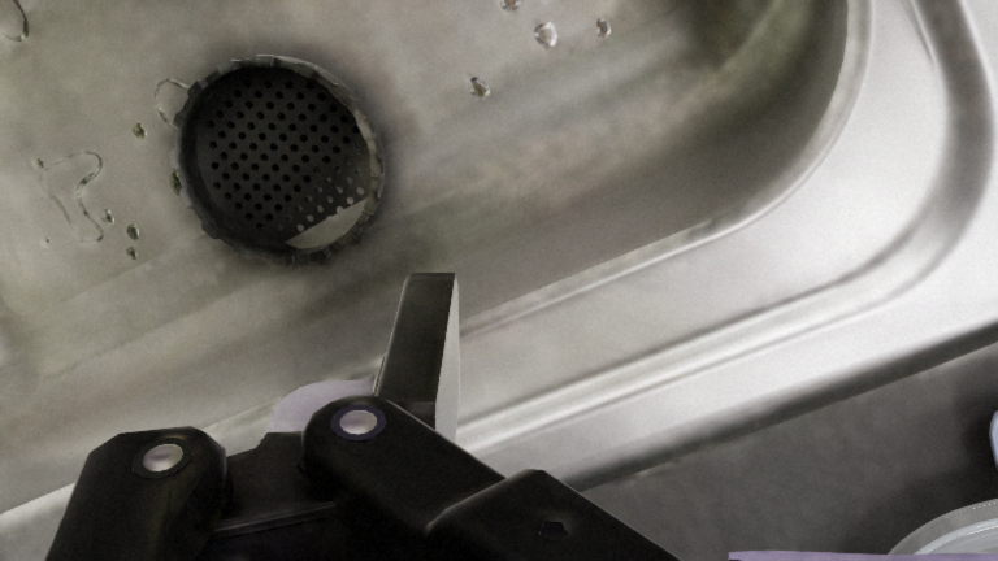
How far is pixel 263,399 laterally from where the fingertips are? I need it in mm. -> 99 millimetres left
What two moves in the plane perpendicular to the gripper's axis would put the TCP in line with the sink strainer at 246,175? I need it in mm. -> 131 millimetres left, 58 millimetres down
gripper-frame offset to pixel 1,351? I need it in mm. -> 238 millimetres left, 135 millimetres down, 223 millimetres forward
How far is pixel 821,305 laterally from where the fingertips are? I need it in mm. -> 31 millimetres right
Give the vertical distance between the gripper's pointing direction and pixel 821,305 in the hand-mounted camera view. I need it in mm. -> 30 millimetres down
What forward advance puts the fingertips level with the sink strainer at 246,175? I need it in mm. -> Around 215 millimetres
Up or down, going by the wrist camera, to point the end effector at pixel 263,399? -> Down
